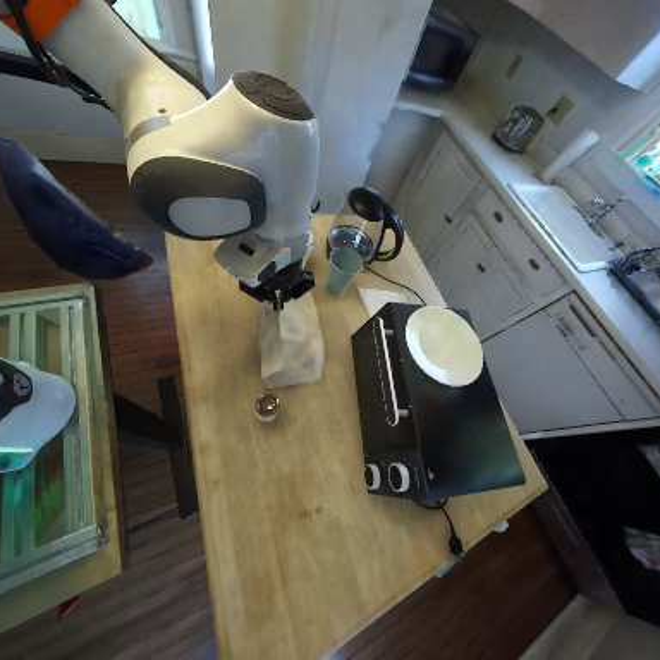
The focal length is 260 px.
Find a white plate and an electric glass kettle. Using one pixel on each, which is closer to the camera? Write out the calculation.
White plate: pixel (459, 360), depth ≈ 51.7 cm
Electric glass kettle: pixel (360, 213), depth ≈ 64.9 cm
Comparison: 51.7 < 64.9
Closer: white plate
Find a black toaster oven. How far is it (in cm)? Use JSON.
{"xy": [425, 423], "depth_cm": 44.0}
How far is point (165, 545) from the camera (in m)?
1.061
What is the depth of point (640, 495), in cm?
111.8
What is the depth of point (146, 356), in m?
1.355
